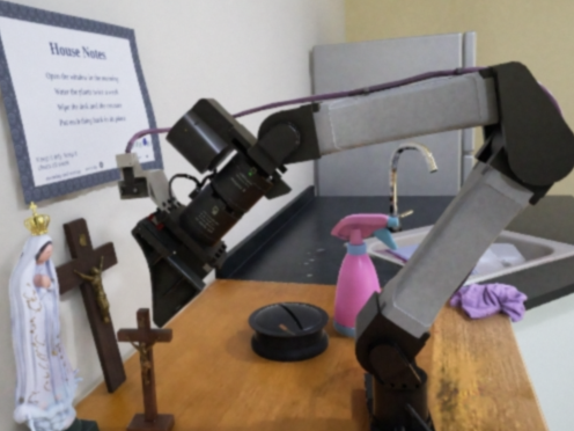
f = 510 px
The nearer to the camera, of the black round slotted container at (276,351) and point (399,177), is the black round slotted container at (276,351).
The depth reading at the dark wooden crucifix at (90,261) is 73.8cm.
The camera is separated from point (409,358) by 58.5cm.
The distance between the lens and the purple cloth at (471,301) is 98.1cm.
